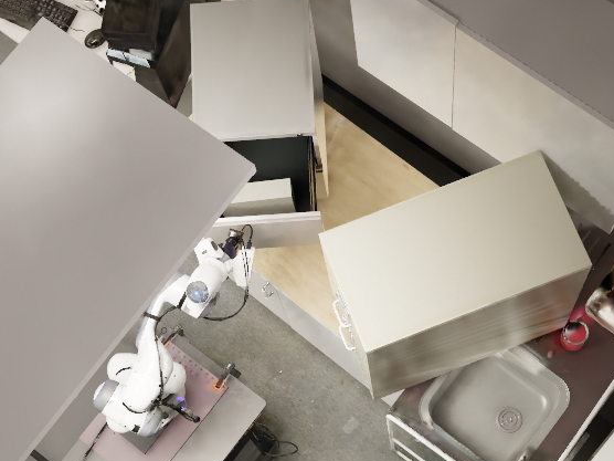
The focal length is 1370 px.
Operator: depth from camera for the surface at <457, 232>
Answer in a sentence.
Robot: The surface at <457, 232> has a depth from the camera of 13.1 feet.
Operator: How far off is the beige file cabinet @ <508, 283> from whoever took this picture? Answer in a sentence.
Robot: From the viewpoint of this photo, the beige file cabinet @ <508, 283> is 12.9 feet away.
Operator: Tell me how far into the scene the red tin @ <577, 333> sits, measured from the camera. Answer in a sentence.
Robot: Seen from the camera, the red tin @ <577, 333> lies at a depth of 14.9 feet.
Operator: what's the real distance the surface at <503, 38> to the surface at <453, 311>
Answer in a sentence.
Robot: The vector from the surface at <503, 38> to the surface at <453, 311> has a length of 2.6 feet.
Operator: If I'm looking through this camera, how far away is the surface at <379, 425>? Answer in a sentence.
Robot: The image puts the surface at <379, 425> at a depth of 18.1 feet.
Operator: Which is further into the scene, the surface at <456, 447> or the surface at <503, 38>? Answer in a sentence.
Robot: Comparing the surface at <456, 447> with the surface at <503, 38>, the object at greater depth is the surface at <456, 447>.
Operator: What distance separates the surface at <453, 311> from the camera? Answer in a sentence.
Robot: The camera is separated from the surface at <453, 311> by 12.9 feet.
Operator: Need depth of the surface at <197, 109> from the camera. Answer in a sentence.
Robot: The camera is separated from the surface at <197, 109> by 14.0 feet.
